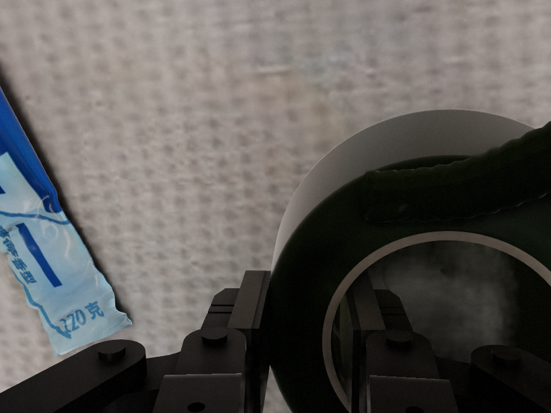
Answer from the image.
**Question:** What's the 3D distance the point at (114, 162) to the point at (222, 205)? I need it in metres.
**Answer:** approximately 0.054 metres

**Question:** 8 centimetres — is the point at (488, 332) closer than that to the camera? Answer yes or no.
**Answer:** no

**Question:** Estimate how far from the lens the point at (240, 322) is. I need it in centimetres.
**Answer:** approximately 12.5 centimetres

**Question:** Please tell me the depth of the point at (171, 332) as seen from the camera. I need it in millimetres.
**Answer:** approximately 296 millimetres

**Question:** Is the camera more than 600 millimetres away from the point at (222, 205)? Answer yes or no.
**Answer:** no

